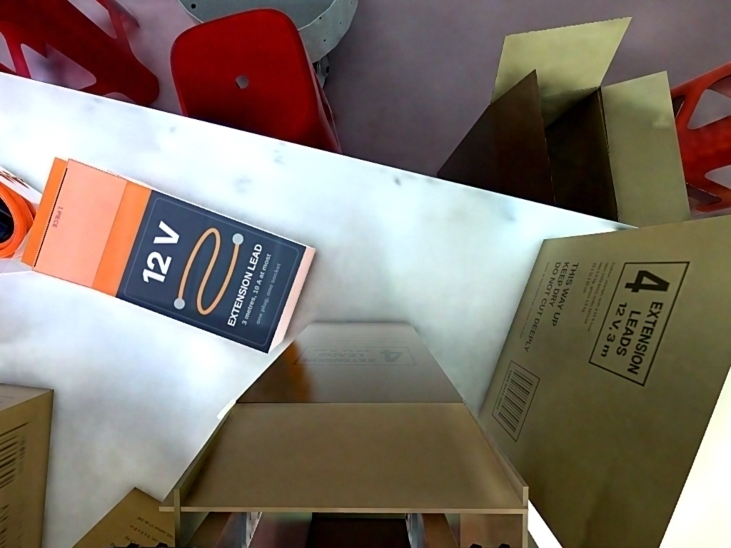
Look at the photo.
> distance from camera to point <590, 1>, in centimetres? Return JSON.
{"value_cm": 112.9}
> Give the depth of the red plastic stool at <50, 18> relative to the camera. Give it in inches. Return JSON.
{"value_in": 31.4}
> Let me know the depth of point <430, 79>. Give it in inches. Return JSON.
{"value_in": 45.0}
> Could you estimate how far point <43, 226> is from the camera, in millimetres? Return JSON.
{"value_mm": 281}
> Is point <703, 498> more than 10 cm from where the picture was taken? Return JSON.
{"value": true}
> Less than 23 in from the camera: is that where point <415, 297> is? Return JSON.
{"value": true}
